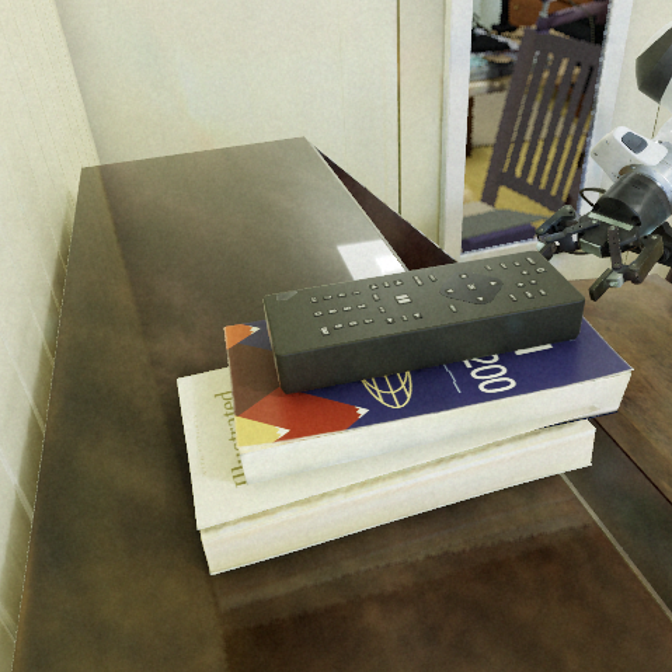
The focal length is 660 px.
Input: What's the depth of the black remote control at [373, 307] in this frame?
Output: 13.0 inches.
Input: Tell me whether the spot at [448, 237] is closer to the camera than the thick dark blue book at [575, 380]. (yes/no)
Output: No.
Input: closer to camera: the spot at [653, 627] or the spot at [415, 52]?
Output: The spot at [653, 627].
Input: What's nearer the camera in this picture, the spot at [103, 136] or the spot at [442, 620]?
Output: The spot at [442, 620].
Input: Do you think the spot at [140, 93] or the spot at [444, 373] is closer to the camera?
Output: The spot at [444, 373].
